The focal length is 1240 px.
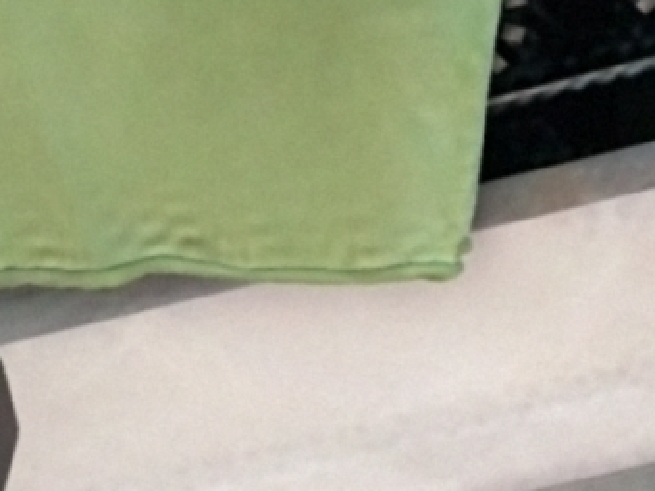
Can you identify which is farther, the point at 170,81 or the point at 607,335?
the point at 607,335

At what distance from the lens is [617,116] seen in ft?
0.615

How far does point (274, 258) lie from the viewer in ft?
0.604

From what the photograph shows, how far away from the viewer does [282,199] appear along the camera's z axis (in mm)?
181

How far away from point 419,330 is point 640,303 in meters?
0.036

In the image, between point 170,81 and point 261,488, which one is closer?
point 170,81

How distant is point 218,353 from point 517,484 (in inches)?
2.15

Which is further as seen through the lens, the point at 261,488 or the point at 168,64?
the point at 261,488

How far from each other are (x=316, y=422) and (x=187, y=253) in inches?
1.55

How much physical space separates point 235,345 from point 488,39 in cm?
6.5

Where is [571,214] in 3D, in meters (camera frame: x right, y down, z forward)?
(0.039, -0.005, 0.196)

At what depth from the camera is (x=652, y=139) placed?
0.617 feet

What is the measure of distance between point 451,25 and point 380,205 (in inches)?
1.08

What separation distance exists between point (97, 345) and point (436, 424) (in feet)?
0.188

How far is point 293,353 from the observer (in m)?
0.204

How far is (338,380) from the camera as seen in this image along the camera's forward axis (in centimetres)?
20.5

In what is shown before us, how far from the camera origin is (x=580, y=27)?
0.605ft

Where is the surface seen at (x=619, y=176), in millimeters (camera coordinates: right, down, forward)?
(45, -11, 190)

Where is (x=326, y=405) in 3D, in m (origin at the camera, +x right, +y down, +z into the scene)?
(0.000, 0.026, 0.206)

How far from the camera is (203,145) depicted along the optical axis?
0.181 meters

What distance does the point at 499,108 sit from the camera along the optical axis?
7.40 inches
